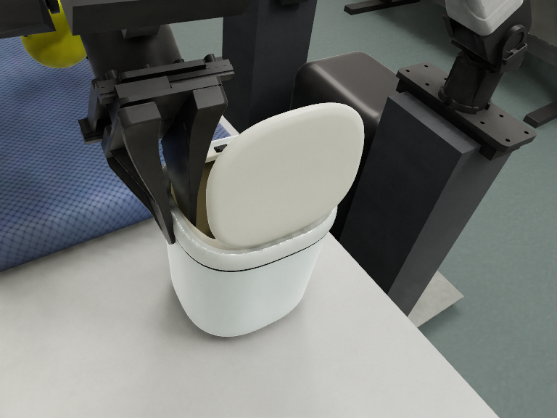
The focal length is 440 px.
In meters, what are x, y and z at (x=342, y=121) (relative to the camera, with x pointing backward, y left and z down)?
(-0.265, -0.039, -0.053)

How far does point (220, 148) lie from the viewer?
1.218 ft

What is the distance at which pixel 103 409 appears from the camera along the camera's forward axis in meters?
0.35

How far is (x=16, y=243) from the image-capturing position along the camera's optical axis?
40.7 cm

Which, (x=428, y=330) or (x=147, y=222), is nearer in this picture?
(x=147, y=222)

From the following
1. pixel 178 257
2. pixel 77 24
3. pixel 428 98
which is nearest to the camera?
pixel 77 24

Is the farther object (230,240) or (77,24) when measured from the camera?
(230,240)

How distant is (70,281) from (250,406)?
211 millimetres

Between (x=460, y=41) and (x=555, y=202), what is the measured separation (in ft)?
4.76

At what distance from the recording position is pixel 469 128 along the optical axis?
575 millimetres

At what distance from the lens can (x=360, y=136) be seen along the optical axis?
28.4cm

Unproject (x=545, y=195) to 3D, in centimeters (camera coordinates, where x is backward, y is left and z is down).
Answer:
(-171.8, -103.9, -5.2)

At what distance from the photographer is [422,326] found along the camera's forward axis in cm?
124.3

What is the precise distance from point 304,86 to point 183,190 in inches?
24.21

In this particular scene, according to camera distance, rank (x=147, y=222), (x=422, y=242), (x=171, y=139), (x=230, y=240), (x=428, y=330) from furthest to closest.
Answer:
(x=428, y=330) > (x=422, y=242) > (x=147, y=222) > (x=171, y=139) > (x=230, y=240)

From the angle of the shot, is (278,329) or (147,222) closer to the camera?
(278,329)

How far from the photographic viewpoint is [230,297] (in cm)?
33.9

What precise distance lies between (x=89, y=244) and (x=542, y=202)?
172.2cm

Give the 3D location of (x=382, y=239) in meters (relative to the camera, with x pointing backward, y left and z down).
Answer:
(-0.743, -0.175, 0.051)

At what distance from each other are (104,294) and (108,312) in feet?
0.07

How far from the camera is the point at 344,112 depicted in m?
0.26

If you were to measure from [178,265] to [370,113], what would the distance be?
533 mm

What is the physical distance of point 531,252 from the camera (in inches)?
58.90
